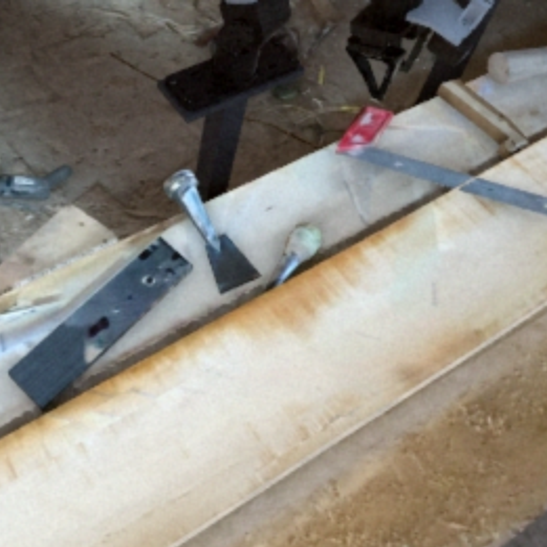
Operator: Judging by the image, how wide do you think the dark plate is, in centimetres? Roughly is fine.
Robot: I'd estimate 6 cm.
Operator: Determine whether the wooden batten near column 489, row 124 or the pale plank is closer to the camera.
Robot: Going with the pale plank.
Operator: Which is closer to where the photo was taken from, the red handled try square or the dark plate?
Robot: Looks like the dark plate.
Operator: How much distance lies between the red handled try square near column 369, row 124 and the wooden batten near column 489, row 124, point to point, in centimetres? Roughly is fine.
Robot: The distance is about 18 cm.
Operator: Guess how far the wide chisel near column 227, row 279 is from the lens. In centimetres, please. Roughly is fine.
Robot: About 103 cm from the camera.
